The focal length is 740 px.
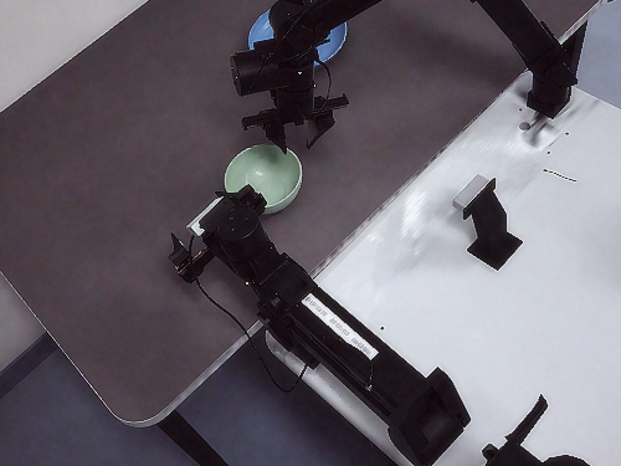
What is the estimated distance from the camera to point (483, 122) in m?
1.31

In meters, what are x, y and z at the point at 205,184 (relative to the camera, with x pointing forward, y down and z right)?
(1.332, -0.087, -0.190)

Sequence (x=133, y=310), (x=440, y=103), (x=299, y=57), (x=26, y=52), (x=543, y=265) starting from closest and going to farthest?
(x=299, y=57)
(x=543, y=265)
(x=133, y=310)
(x=440, y=103)
(x=26, y=52)

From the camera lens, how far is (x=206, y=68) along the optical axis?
1.49 metres

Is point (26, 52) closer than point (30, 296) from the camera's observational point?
No

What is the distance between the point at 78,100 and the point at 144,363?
0.61m

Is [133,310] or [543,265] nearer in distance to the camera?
[543,265]

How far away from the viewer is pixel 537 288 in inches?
44.15

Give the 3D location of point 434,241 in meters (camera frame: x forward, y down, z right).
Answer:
(1.195, 0.014, 0.200)

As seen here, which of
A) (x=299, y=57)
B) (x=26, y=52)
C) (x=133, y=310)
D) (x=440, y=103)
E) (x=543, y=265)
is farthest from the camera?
(x=26, y=52)

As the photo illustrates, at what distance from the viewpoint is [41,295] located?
1261 millimetres

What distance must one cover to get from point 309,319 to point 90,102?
804mm

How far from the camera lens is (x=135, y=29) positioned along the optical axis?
1.58m

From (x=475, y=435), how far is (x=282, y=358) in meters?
0.31

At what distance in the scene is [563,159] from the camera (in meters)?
1.24

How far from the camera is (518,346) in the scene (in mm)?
1078

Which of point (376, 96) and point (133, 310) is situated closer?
point (133, 310)

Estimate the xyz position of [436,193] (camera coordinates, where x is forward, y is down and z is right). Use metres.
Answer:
(1.244, -0.067, 0.212)

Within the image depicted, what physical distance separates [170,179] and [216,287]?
25.2 cm

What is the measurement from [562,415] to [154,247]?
2.314ft

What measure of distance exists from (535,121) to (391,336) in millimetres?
474

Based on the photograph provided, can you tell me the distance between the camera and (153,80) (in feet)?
4.89

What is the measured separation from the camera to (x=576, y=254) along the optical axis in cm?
114.1
